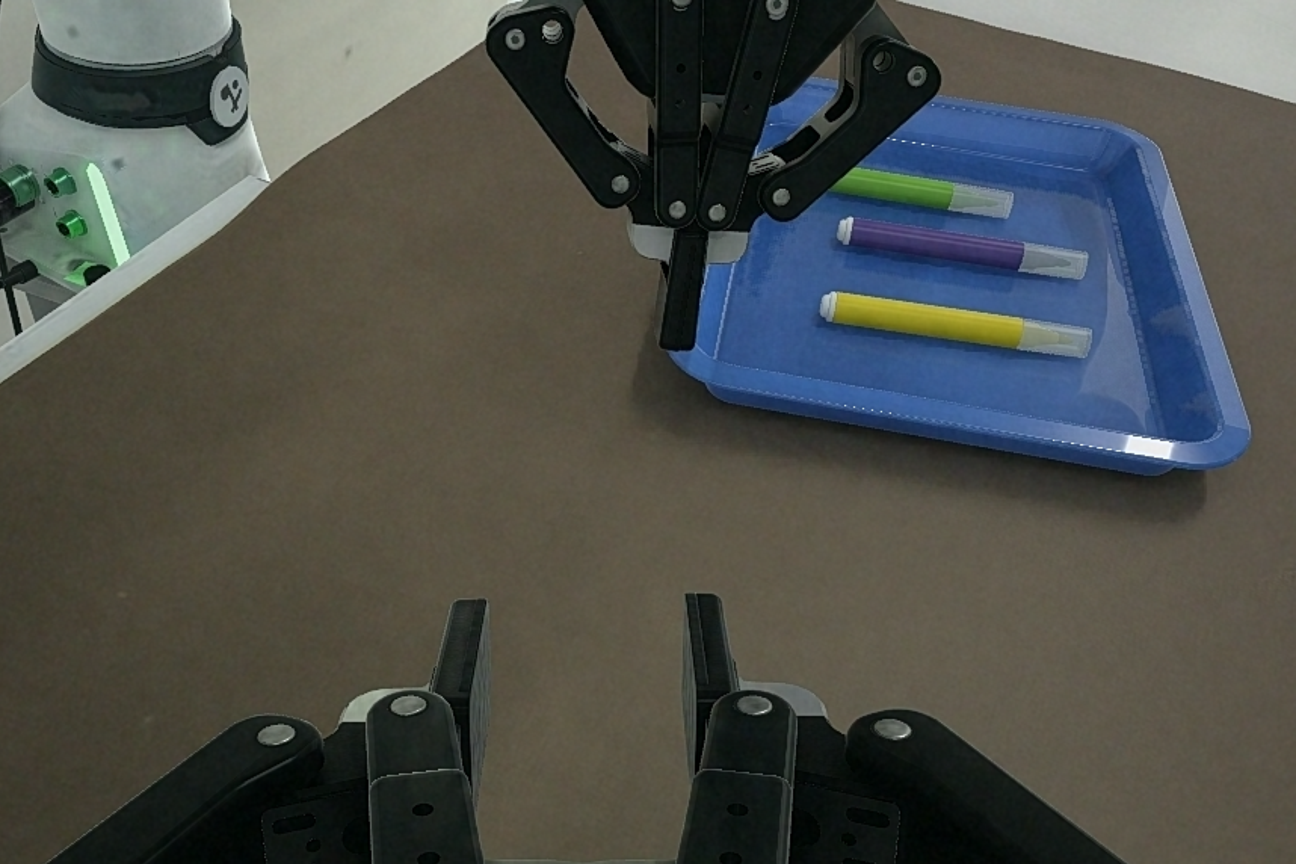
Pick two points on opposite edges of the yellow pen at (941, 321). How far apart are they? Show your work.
Physical size ≈ 10.1 cm
Edge pixels: (820, 305), (1022, 333)
Size in pixels = sqrt((1022 - 820)^2 + (333 - 305)^2) = 204 px
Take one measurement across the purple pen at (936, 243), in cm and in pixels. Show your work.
Physical size ≈ 10.0 cm
Edge pixels: (838, 229), (1022, 256)
Size in pixels = sqrt((1022 - 838)^2 + (256 - 229)^2) = 186 px
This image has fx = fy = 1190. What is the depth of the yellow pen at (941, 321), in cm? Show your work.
Distance = focal length * physical size / size in pixels = 1190 * 10.1 / 204 = 58.9 cm
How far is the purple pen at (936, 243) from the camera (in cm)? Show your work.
Distance = focal length * physical size / size in pixels = 1190 * 10.0 / 186 = 64.0 cm
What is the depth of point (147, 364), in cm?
56.3
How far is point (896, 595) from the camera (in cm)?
48.7
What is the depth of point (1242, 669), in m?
0.470
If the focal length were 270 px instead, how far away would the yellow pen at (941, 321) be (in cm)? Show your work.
Distance = focal length * physical size / size in pixels = 270 * 10.1 / 204 = 13.4 cm
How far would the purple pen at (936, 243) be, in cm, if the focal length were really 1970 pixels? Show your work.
Distance = focal length * physical size / size in pixels = 1970 * 10.0 / 186 = 105.9 cm
